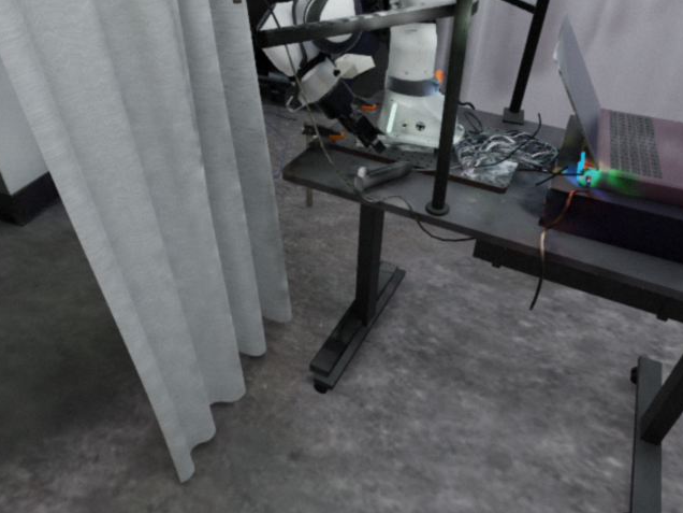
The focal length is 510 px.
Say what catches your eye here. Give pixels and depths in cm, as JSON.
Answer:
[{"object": "laptop", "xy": [645, 160], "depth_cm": 99.4}, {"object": "black cylinder", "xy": [389, 171], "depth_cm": 113.5}, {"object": "black box", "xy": [655, 227], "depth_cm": 93.9}]

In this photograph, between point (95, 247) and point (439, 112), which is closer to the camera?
point (95, 247)

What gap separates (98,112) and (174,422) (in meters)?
0.753

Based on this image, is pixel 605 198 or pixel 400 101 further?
pixel 400 101

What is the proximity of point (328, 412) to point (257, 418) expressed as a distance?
8.61 inches

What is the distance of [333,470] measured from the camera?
1.468 metres

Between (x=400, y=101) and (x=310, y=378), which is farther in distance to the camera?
(x=310, y=378)

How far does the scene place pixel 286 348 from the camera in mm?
1802

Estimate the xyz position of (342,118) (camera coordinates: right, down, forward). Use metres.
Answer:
(0.002, -0.295, 1.081)

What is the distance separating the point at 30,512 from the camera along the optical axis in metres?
1.353

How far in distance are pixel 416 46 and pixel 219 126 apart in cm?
50.1

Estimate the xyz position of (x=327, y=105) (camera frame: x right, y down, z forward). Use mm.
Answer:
(-29, -306, 1022)

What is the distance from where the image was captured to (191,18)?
107.0cm

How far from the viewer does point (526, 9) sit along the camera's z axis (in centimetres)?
134.7

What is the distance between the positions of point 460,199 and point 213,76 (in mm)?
626

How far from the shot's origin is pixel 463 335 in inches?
74.26

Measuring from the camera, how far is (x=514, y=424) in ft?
5.264

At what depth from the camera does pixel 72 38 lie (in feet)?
2.554
